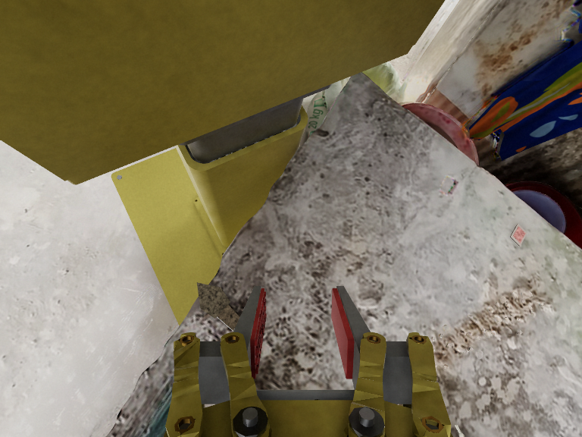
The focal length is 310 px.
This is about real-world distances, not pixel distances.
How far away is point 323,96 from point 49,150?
3.254 feet

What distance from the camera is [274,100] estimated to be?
23.9 centimetres

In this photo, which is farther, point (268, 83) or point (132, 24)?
point (268, 83)

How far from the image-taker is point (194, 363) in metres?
0.120

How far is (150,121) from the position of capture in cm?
18.8

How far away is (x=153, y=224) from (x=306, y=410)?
789 millimetres

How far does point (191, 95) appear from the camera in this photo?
0.609ft

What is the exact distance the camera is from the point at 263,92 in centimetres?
22.1

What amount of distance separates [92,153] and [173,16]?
0.334 ft

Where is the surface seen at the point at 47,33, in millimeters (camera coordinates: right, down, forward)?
(-91, -69, 115)

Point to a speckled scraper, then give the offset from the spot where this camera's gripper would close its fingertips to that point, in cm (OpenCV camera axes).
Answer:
[210, 305], offset (-8.9, 3.5, 12.0)

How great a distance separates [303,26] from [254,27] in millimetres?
34

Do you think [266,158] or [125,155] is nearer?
[125,155]

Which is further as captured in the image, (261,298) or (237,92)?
(237,92)

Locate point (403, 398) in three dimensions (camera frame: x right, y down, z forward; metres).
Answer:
(0.049, 0.078, 0.134)

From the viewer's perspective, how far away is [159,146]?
218 mm

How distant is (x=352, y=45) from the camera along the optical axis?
22.3 cm

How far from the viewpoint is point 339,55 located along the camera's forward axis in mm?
226
